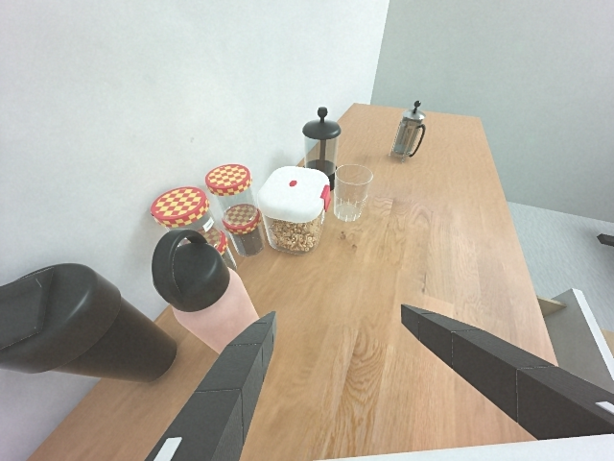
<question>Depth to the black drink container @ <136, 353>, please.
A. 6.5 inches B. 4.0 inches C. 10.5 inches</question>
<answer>C</answer>
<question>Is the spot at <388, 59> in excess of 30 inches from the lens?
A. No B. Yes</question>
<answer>B</answer>
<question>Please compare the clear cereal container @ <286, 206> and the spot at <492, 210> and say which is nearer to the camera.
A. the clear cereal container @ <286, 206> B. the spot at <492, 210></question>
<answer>A</answer>
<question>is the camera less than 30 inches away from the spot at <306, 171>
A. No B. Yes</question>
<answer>B</answer>
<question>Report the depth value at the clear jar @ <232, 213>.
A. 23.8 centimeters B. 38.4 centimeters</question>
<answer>B</answer>
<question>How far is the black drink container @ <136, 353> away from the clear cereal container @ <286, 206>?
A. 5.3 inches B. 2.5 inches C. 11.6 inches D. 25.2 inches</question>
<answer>C</answer>
